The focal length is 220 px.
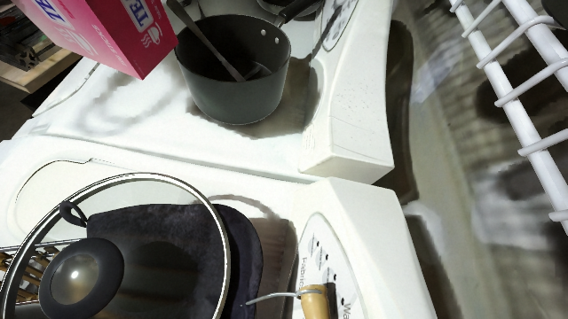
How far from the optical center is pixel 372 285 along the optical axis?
19.3cm

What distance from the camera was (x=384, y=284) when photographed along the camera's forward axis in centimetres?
19.7

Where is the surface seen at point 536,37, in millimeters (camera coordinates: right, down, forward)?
(101, -49, 89)

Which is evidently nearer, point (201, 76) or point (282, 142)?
point (201, 76)

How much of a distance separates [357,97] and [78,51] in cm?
38.4

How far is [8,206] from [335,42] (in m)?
0.583

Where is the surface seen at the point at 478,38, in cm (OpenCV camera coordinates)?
(10.2, -6.3, 11.6)

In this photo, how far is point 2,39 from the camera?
57.6cm

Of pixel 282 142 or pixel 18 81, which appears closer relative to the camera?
pixel 282 142

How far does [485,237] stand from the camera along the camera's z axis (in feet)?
1.347

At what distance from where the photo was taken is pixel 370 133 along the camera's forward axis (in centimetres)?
35.7

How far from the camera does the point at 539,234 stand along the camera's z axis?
1.091ft

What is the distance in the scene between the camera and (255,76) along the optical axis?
1.559ft

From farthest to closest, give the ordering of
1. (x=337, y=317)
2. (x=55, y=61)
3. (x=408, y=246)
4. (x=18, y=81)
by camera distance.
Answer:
(x=55, y=61)
(x=18, y=81)
(x=408, y=246)
(x=337, y=317)

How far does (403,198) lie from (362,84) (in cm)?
42.1

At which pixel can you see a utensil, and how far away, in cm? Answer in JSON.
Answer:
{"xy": [236, 75], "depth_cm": 40.4}

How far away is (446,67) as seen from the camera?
1.846 ft

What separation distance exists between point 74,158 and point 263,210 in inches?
11.88
